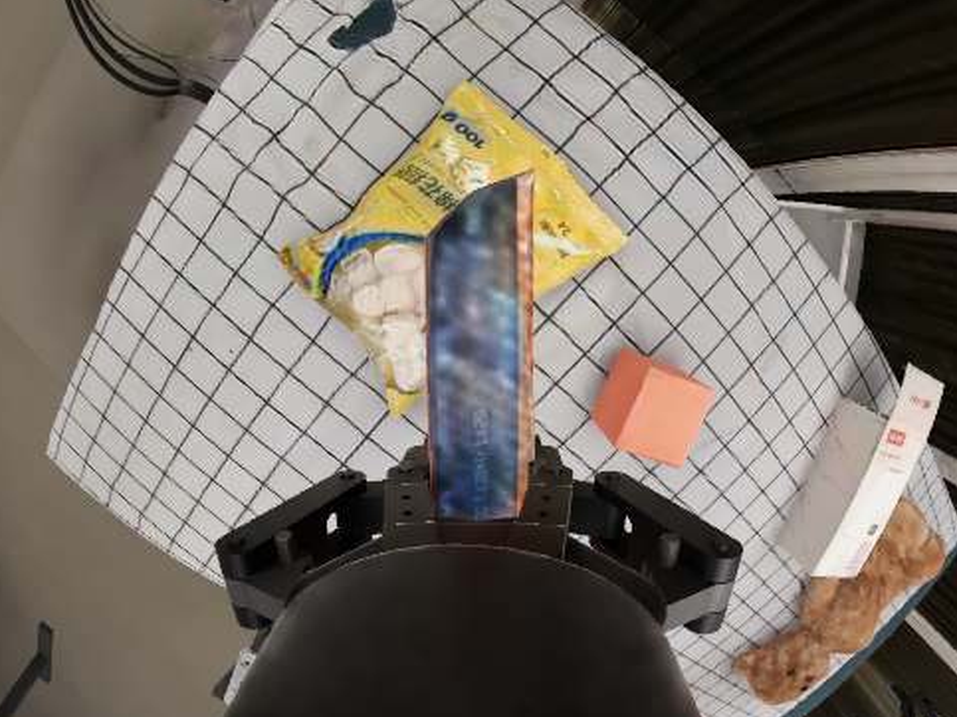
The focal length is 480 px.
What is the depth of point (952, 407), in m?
0.669
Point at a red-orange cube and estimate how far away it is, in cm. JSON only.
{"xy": [664, 409], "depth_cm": 36.5}
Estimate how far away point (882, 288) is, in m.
0.873
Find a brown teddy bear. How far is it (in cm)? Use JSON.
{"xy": [797, 656], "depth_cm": 51.3}
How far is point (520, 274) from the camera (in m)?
0.147
